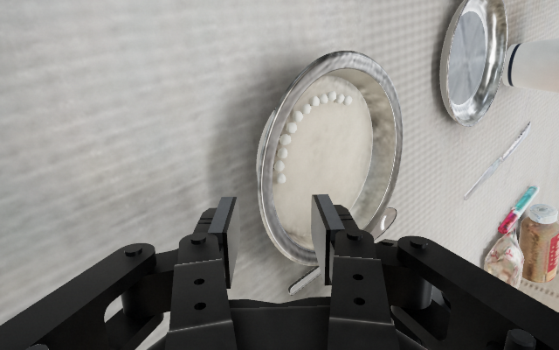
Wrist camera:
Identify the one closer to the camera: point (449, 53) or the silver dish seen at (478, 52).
point (449, 53)
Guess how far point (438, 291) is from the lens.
7.9 inches
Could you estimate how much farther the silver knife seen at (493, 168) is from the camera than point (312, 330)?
17.0 inches
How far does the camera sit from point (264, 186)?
7.4 inches
